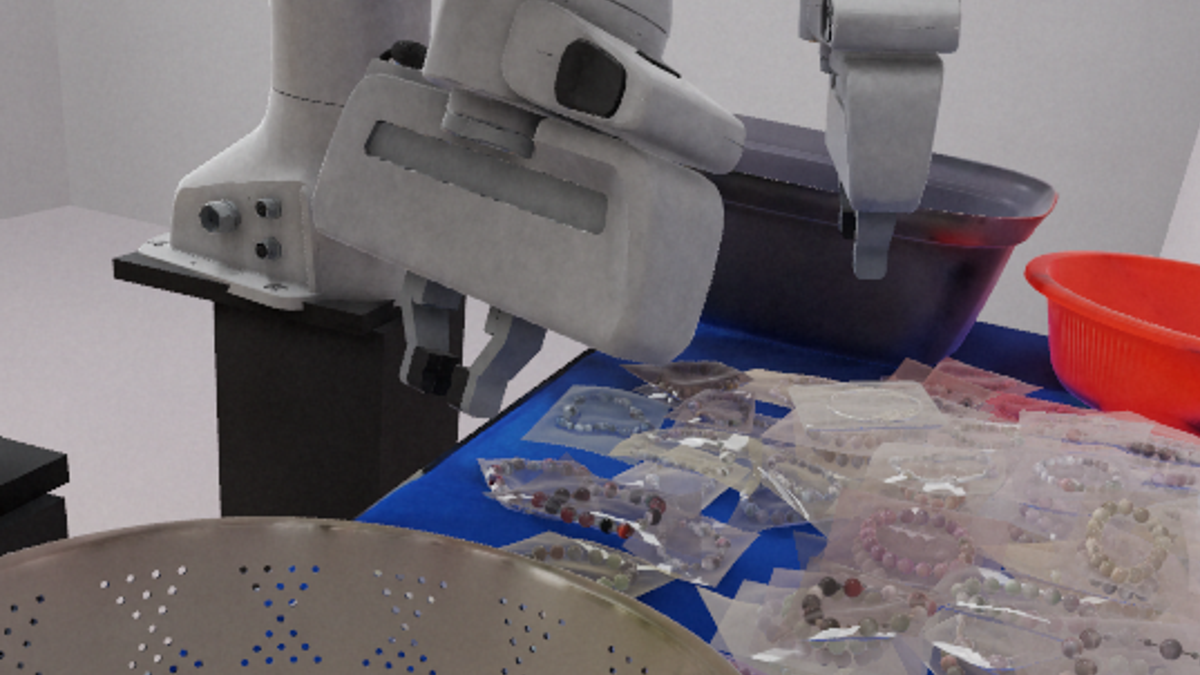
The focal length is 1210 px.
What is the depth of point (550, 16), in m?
0.432
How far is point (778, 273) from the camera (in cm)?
94.3
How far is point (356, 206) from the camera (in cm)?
51.8
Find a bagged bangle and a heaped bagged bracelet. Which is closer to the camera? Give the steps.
Bagged bangle: at (854, 416), depth ≈ 72.6 cm
Heaped bagged bracelet: at (718, 535), depth ≈ 63.5 cm
Comparison: 63.5 < 72.6
Answer: heaped bagged bracelet
